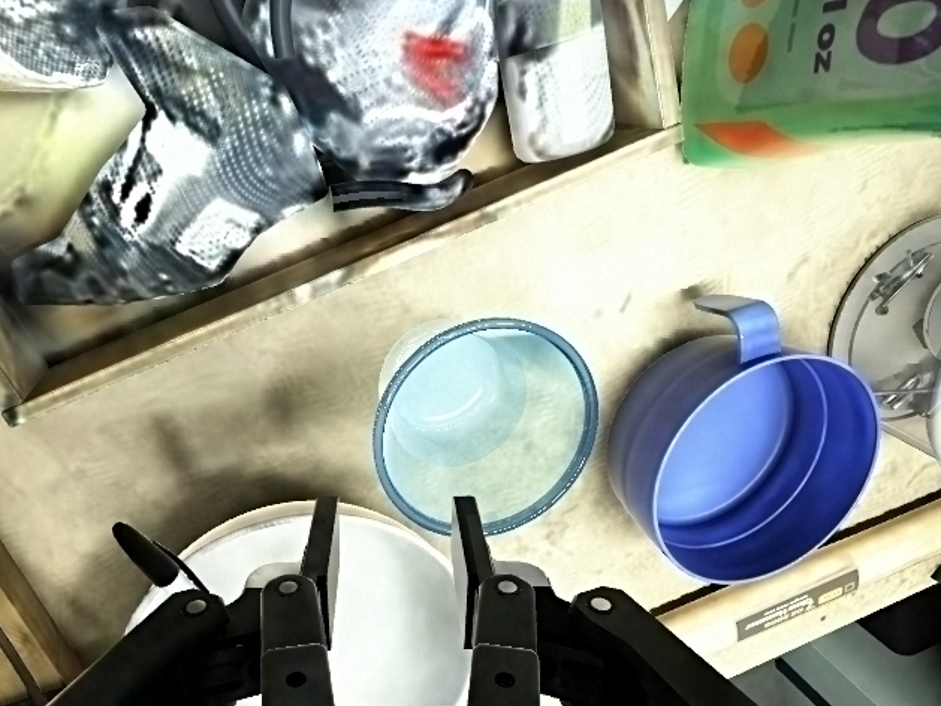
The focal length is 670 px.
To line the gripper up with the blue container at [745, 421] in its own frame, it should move 17 cm right and 3 cm down.
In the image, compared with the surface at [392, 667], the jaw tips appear higher.
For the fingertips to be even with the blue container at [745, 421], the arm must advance 14 cm.
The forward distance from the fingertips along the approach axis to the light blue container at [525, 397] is 9 cm.
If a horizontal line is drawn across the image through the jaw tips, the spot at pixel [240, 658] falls below it.
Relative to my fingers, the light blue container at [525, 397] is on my right.
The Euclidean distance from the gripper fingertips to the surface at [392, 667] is 15 cm.
